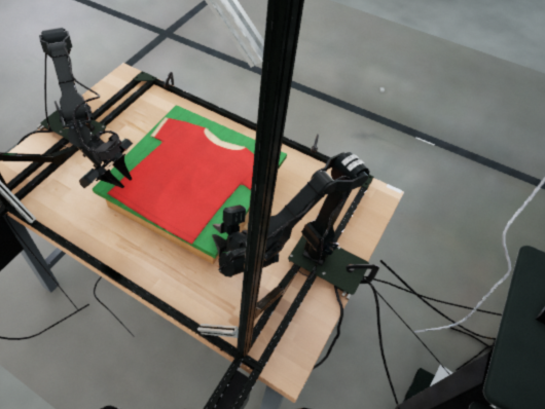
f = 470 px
**Question:** Find the distance between the spot at pixel (69,114) and the camera. Use centimetres. Digits only.
**Answer:** 123

**Question:** For the spot at pixel (288,133) and the spot at pixel (69,330), whose distance to the camera is larger?
**Answer:** spot at pixel (288,133)

**Question:** Estimate how far the spot at pixel (299,223) lies from the spot at pixel (334,370) in the physical scene. Use centimetres. Digits only.
**Answer:** 82

**Question:** What's the extra depth of the spot at pixel (432,380) beyond the spot at pixel (299,223) (centimetres)? Digits only.
**Answer:** 44

**Question:** Is the spot at pixel (334,370) farther from the camera than the spot at pixel (462,263)?
**Answer:** nope

